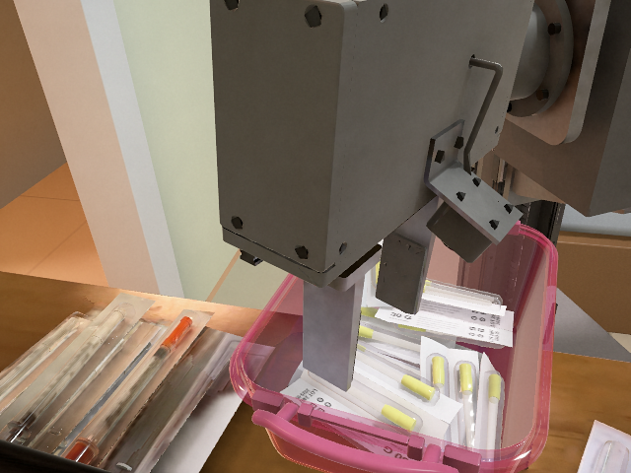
<question>What's the camera-distance offset of the needle packet seen at x=488, y=375 beyond pixel x=333, y=236 (centimetres)?</question>
<answer>~14.5 cm</answer>
<question>Tell me how far into the scene pixel x=69, y=113 sits, measured from the camera. Report lengths in centimetres.</question>
<answer>~124.0 cm</answer>
<question>What is the range offset of pixel x=617, y=84 behind the syringe packet seen at x=108, y=322 (centimetres)?</question>
<answer>~13.9 cm</answer>
<question>Let me check the distance from the syringe packet seen at x=108, y=322 to the needle packet seen at x=488, y=375. Report lengths in centimetres.</question>
<answer>~22.9 cm</answer>
<question>Tell me the distance between the camera and pixel x=246, y=244. Report lengths in centimetres.</question>
<answer>~18.1 cm</answer>
<question>Order pixel x=90, y=3 and pixel x=199, y=123 by distance to the camera: which is closest?</question>
<answer>Pixel x=90, y=3</answer>
<question>distance pixel x=333, y=236 and pixel x=69, y=113
Report lengths in centimetres.</question>
<answer>~124.8 cm</answer>
<question>Looking at this photo, what's the depth of pixel x=340, y=446 (centimetres)?</question>
<answer>~20.8 cm</answer>
